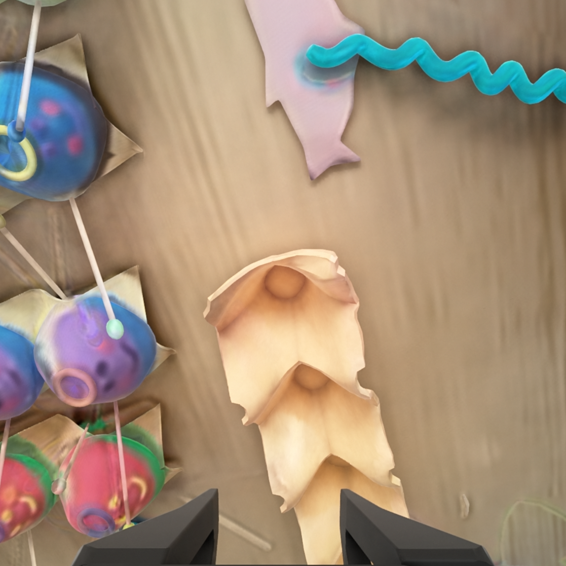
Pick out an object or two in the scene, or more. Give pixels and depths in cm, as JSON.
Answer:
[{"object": "pink fish cutout", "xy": [321, 68], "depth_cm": 19.6}, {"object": "tan egg carton strip", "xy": [270, 357], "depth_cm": 22.3}]

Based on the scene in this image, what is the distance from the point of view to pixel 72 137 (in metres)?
0.179

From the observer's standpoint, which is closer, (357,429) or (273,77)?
(273,77)

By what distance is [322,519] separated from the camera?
0.873 ft

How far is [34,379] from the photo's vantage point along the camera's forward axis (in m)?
0.229

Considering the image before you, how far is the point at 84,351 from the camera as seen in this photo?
0.683 ft

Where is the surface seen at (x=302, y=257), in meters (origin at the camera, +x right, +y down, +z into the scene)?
(0.007, -0.009, 0.199)

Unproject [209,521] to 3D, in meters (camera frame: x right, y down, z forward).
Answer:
(-0.021, 0.069, 0.168)

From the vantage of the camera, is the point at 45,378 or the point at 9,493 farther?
the point at 9,493

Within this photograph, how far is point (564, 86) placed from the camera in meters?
0.194

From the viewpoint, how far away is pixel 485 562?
0.116m

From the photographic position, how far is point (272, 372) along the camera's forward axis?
220mm

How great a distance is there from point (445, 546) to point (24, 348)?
17.3 centimetres

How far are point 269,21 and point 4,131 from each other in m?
0.089

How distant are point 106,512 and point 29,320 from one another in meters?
0.084

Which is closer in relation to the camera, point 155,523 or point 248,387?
point 155,523

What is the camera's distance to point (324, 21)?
0.190 meters

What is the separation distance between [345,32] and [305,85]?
21 millimetres
